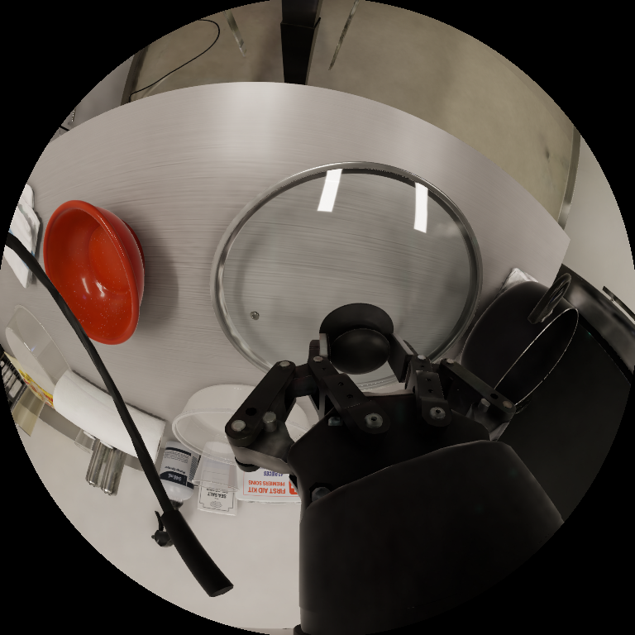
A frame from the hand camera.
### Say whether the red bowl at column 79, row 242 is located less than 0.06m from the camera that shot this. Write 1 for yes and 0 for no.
0

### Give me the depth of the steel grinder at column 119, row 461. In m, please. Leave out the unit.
0.316

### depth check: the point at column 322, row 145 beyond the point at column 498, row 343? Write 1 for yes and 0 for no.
0

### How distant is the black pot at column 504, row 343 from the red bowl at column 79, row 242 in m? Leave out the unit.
0.539

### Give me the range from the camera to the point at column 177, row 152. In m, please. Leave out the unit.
0.133

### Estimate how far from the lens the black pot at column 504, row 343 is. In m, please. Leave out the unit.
0.210

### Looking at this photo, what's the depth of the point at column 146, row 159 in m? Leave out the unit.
0.127

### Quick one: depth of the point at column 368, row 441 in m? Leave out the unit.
0.065

